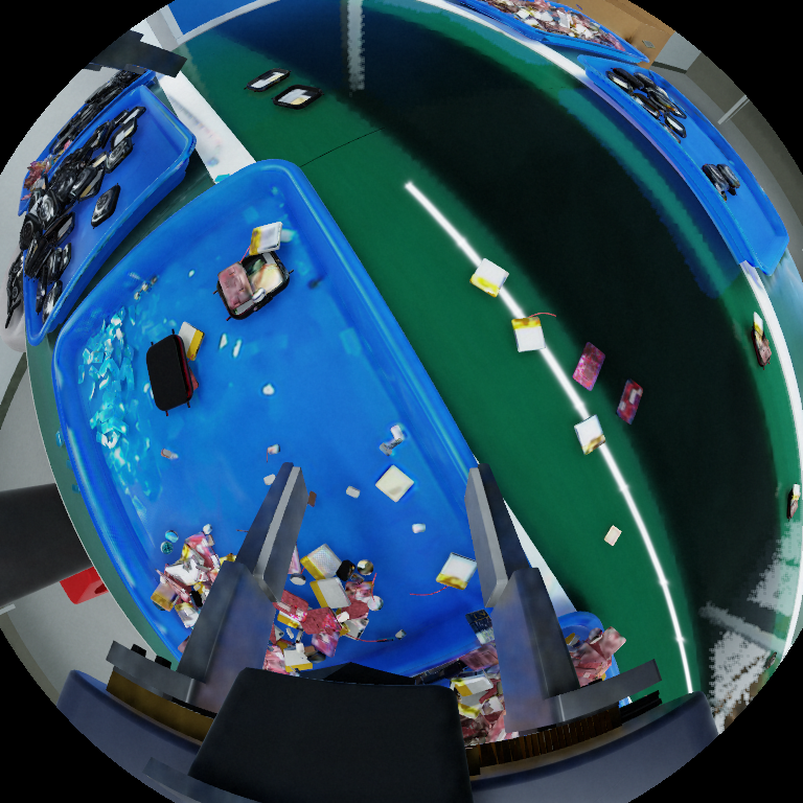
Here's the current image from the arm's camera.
Distance from the claw tips to the open gadget case at pixel (241, 300) is estimated at 5.2 inches.
To center the point at (342, 96) on the tool axis, the gripper moves 1.9 inches left and 9.3 inches up.
To reach the point at (668, 175), the hand has to go right.
The forward offset of the point at (342, 96) from the gripper's fingertips along the gripper's axis is 8.6 inches.
